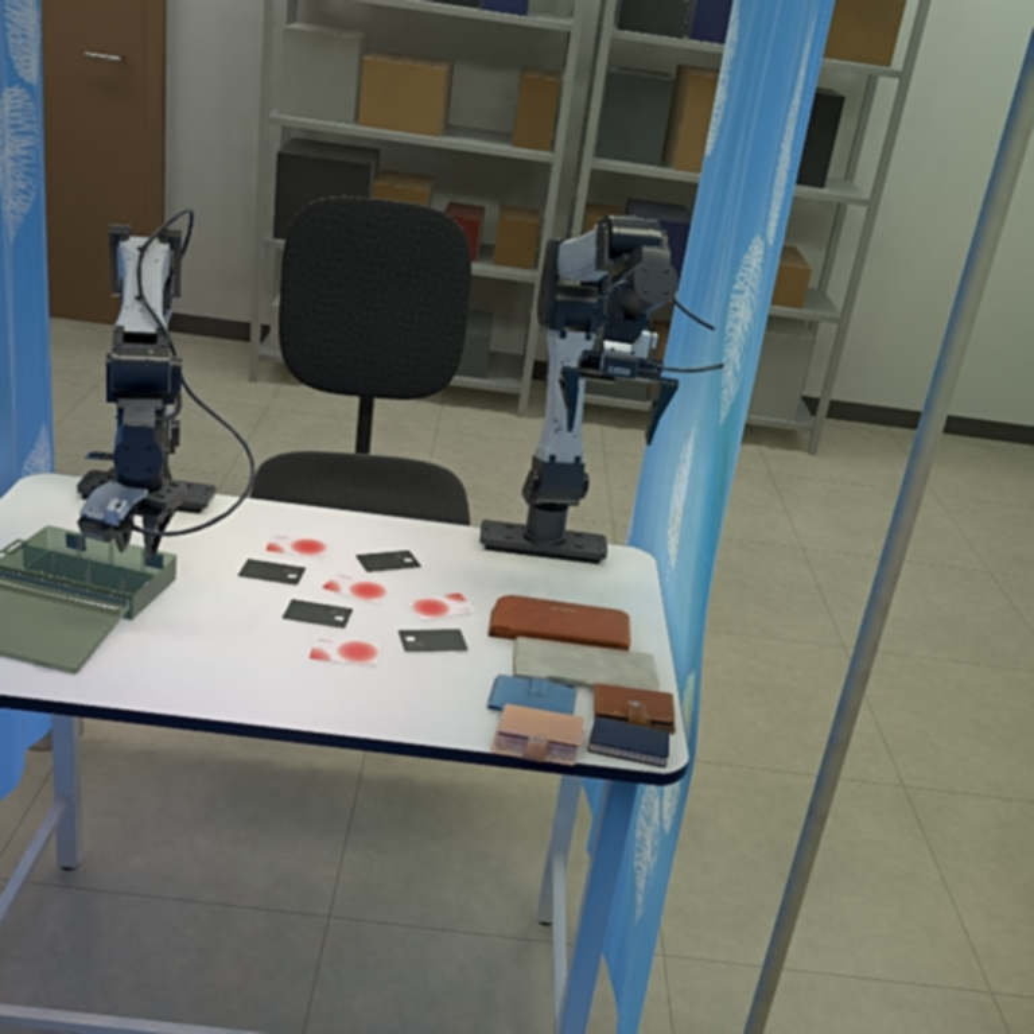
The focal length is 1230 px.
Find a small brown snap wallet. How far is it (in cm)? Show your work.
Pixel: (621, 706)
Edges: (593, 703), (674, 714)
Size in pixels = √((674 − 593)² + (714 − 703)²) = 82 px
Actual size ≈ 10.1 cm
Distance from the camera = focal length × actual size ÷ size in pixels = 1230 × 10.1 ÷ 82 = 151.5 cm
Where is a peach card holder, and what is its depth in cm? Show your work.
Pixel: (544, 729)
Edges: (496, 728), (582, 743)
Size in pixels = √((582 − 496)² + (743 − 728)²) = 87 px
Actual size ≈ 10.1 cm
Distance from the camera = focal length × actual size ÷ size in pixels = 1230 × 10.1 ÷ 87 = 142.8 cm
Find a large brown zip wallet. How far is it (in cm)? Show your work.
Pixel: (605, 632)
Edges: (490, 615), (630, 628)
Size in pixels = √((630 − 490)² + (628 − 615)²) = 141 px
Actual size ≈ 19.5 cm
Distance from the camera = focal length × actual size ÷ size in pixels = 1230 × 19.5 ÷ 141 = 170.1 cm
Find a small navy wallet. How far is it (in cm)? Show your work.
Pixel: (657, 743)
Edges: (591, 734), (668, 750)
Size in pixels = √((668 − 591)² + (750 − 734)²) = 79 px
Actual size ≈ 9.4 cm
Distance from the camera = focal length × actual size ÷ size in pixels = 1230 × 9.4 ÷ 79 = 146.4 cm
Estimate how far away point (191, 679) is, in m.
1.491
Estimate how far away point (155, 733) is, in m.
2.586
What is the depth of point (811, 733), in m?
2.913
